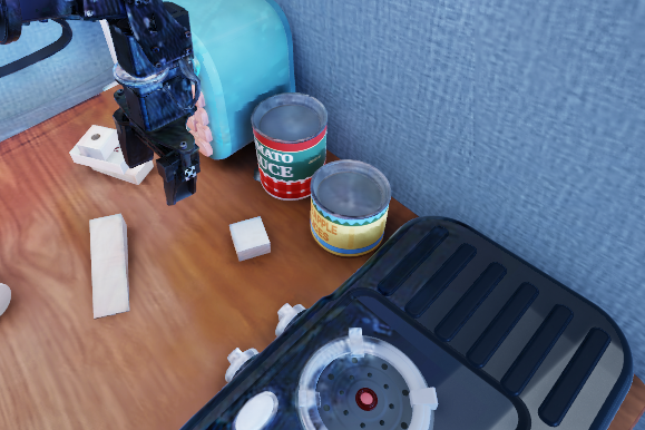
Do you know how wide the yellow pineapple can at (350, 208) is, in m? A rough figure will do.
0.06 m
How wide is the long wooden wedge block at (107, 279) from the gripper's point of view, in m? A rough figure will do.
0.03 m
Measure the straight-line distance from the yellow pineapple can at (350, 208) to the white square block at (244, 242). Report lengths in m. A rough figure will do.
0.10 m
open gripper how much for the white square block at (244, 242), in m? A rough figure will do.
0.03 m
